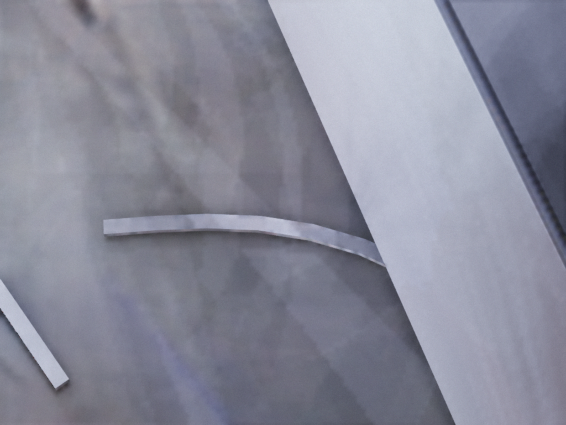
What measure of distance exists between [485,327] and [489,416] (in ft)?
0.153

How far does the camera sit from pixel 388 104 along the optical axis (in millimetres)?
579

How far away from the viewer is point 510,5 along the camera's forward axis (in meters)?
0.477

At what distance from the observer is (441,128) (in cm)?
52.1

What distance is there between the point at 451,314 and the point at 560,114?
142 millimetres

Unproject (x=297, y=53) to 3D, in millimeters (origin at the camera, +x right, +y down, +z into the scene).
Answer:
(5, -56, 707)

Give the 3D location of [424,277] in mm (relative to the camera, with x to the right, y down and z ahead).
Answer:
(44, 20, 615)

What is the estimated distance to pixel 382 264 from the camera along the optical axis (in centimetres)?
71.9

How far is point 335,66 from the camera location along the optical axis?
2.103ft

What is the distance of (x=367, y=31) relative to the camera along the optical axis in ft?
1.878

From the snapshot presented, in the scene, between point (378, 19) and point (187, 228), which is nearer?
point (378, 19)

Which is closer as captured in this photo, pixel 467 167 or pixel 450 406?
pixel 467 167

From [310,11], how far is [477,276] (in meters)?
0.147

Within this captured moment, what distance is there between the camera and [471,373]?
1.950ft

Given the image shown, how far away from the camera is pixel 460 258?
553 mm

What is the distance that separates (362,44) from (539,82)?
12.6 cm

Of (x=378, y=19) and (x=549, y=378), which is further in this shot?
(x=378, y=19)
